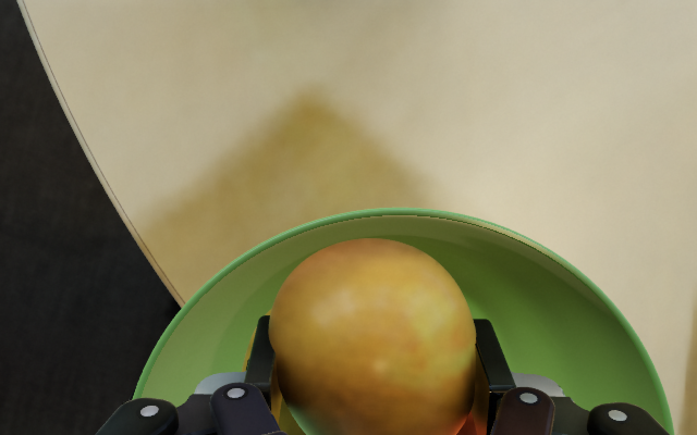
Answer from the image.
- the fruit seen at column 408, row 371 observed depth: 171 millimetres.
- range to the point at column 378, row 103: 271 millimetres.
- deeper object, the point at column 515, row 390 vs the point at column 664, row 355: The point at column 664, row 355.
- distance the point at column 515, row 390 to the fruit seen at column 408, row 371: 25 millimetres.
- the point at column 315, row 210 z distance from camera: 275 millimetres.
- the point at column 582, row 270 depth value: 277 millimetres.
